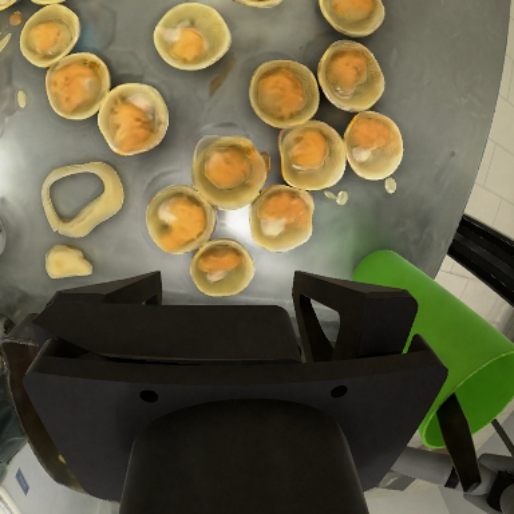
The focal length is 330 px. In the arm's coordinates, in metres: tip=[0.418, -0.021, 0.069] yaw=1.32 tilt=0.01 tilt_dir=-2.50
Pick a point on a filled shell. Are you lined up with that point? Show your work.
Filled shell: pixel (291, 217)
Spot straight below the gripper: (224, 219)
Error right in the picture ≈ 0.052 m
Error up in the picture ≈ 0.008 m
Picture right, in the arm's axes = (cos(yaw), sin(yaw)) = (cos(1.32), sin(1.32)) = (0.248, 0.969)
Picture up, in the arm's axes = (-sin(yaw), cos(yaw)) = (-0.969, 0.248)
Move = error right × picture right + error up × picture up = 0.052 × (0.248, 0.969) + 0.008 × (-0.969, 0.248) = (0.005, 0.052) m
Target = tip + move = (0.418, -0.021) + (0.005, 0.052) = (0.423, 0.031) m
Length of the move = √(0.005² + 0.052²) = 0.052 m
Lined up (within 0.02 m)? 0.052 ≥ 0.02, so no
